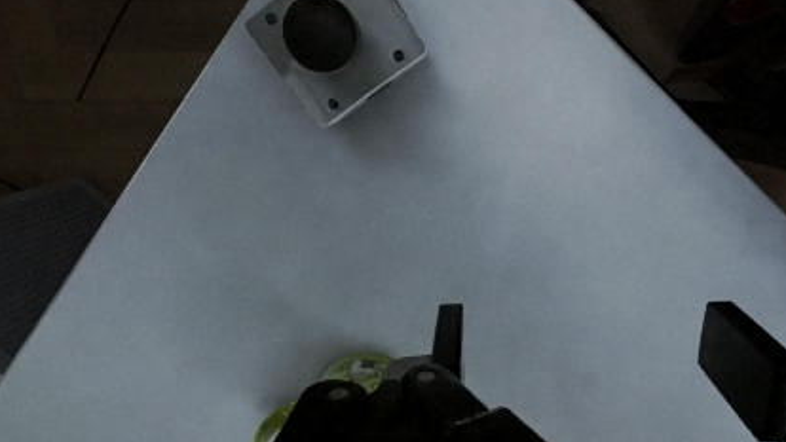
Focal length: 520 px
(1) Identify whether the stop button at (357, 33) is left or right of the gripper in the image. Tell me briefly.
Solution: Left, as far as I can tell.
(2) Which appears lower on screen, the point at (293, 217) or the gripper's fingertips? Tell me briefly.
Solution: In the image, the gripper's fingertips appear lower than the point at (293, 217).
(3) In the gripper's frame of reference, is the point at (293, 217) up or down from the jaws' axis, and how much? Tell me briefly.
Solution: It's 3.1 cm down in the gripper's frame.
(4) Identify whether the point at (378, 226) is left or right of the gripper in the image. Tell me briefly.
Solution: Left, as far as I can tell.
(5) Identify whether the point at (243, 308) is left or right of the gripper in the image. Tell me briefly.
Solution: Left, as far as I can tell.
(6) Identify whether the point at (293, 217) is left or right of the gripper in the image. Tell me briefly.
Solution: Left, as far as I can tell.
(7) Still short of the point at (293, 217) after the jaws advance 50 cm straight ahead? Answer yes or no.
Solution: no
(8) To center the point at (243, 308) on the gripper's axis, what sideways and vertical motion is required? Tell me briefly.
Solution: Shift 21.3 cm left and 10.5 cm down.
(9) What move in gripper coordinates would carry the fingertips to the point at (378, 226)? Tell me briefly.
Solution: You'd move 10.3 cm left, 3.9 cm down and 23.0 cm forward.
